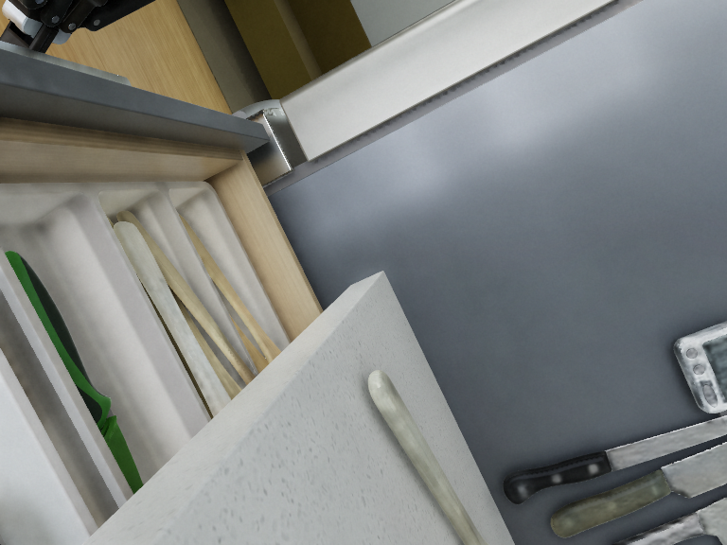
How far does the whitish utensil at <218, 403> lie from the point of view of this shot? No need to be exact.
39 centimetres.
How far does the knife at <687, 470> lie from the point of view of this shot? No need to be exact.
53 centimetres.
How far does the long utensil at <392, 402> lie from the point of view of this shot? No need to be exact.
34 centimetres.
How far does the long straight panel at <416, 70> lie from the point of view of this shot? No need to be exact.
55 centimetres.
How far does the wooden utensil at <244, 373> lie from the point of view of this shot? No need to be exact.
44 centimetres.
How far does point <523, 117> lie from the point of view of this shot? No need to be exact.
51 centimetres.
